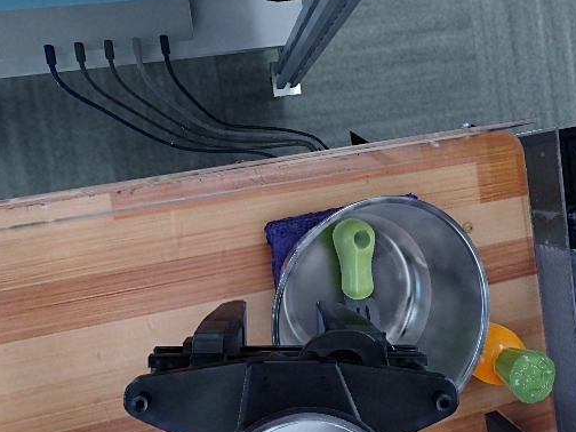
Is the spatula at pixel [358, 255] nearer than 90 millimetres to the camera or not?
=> No
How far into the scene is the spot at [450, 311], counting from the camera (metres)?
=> 0.209 metres
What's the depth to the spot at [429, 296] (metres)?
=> 0.224 metres
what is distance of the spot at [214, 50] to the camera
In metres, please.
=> 0.527 metres
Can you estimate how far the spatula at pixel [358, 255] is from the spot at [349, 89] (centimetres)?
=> 66.0 centimetres
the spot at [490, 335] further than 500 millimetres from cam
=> No
